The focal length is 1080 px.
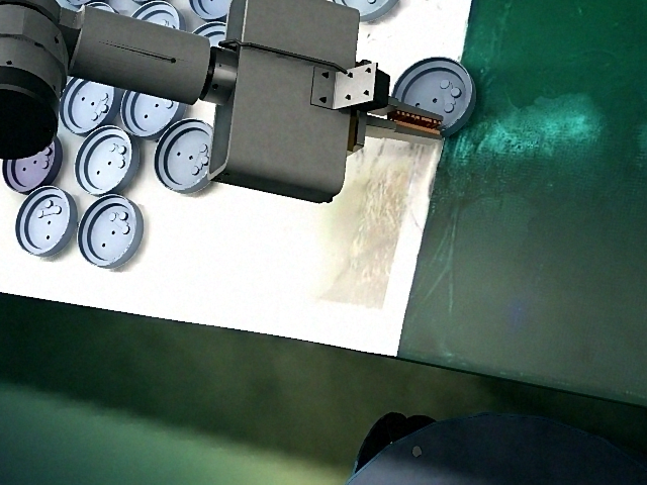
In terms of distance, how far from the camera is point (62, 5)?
1.041 metres

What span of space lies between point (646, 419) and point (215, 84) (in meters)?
0.928

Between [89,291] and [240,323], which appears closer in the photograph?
[240,323]

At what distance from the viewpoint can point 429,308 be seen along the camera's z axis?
0.780 m

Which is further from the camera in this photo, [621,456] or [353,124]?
[621,456]

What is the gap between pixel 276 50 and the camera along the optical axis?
0.715 m

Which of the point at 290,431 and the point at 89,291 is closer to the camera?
the point at 89,291

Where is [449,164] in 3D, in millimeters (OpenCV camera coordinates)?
(94, -58, 802)

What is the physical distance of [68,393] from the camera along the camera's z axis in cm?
188.9

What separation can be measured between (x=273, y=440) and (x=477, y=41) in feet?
3.249

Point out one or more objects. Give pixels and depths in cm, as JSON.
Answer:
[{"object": "blue-grey round casing", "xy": [34, 218], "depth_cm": 98.0}]

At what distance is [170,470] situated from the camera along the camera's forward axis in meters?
1.748

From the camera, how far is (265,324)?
2.759 feet

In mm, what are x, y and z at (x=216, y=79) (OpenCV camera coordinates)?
(-70, -107, 709)

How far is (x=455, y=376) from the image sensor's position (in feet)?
5.114

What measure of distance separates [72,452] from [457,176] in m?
1.250

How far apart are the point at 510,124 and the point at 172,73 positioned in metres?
0.252

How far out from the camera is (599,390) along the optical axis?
70.8 cm
